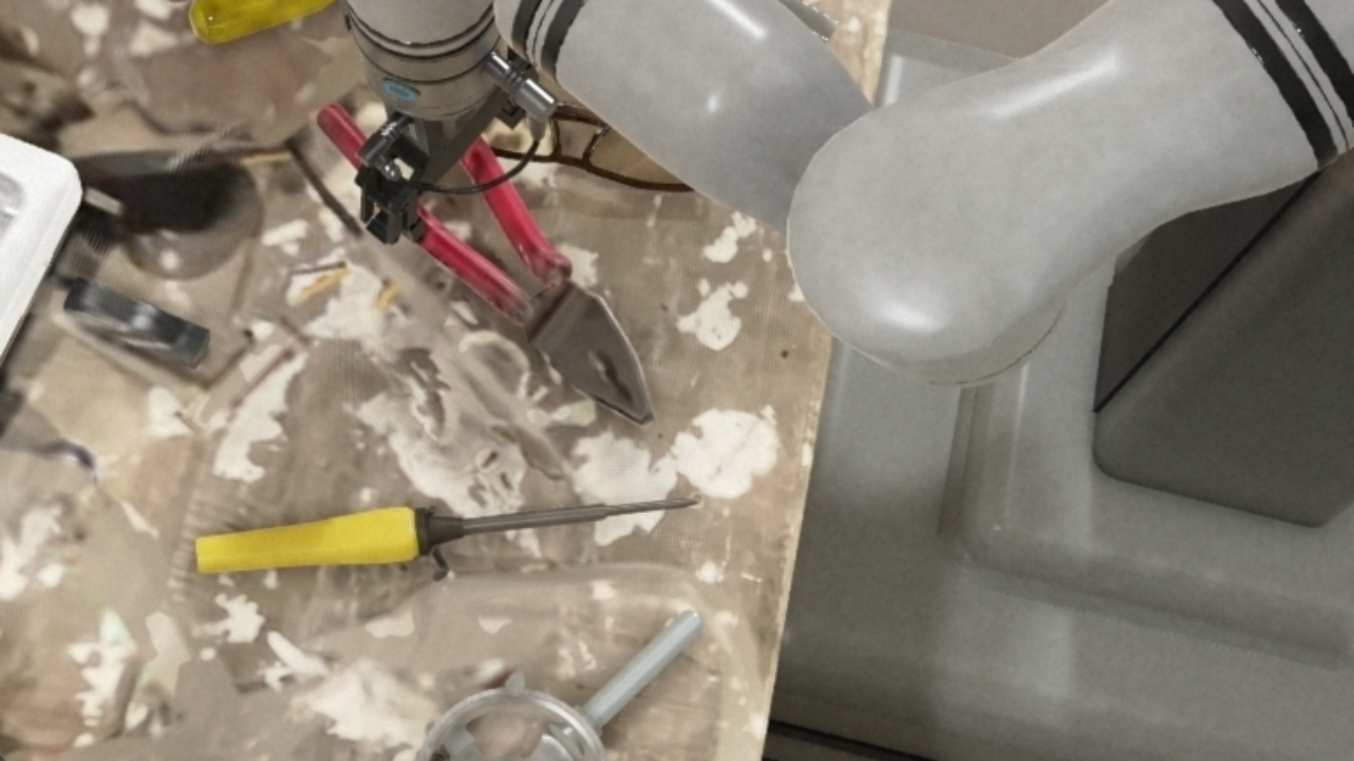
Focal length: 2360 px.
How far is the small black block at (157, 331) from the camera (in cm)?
106.1
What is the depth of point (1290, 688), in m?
1.496
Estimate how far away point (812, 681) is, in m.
1.495
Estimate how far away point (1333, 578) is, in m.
1.486
